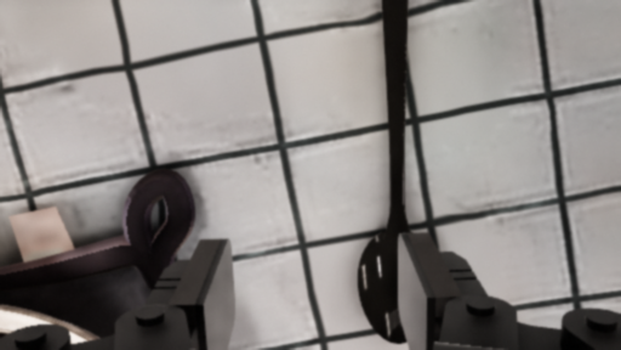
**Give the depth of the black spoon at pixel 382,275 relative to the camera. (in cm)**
24.2

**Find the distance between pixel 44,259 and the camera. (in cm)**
23.8

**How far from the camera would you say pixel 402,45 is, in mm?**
226

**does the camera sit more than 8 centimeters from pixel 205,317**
yes

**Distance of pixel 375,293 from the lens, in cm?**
24.1

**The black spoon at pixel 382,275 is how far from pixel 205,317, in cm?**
12.8

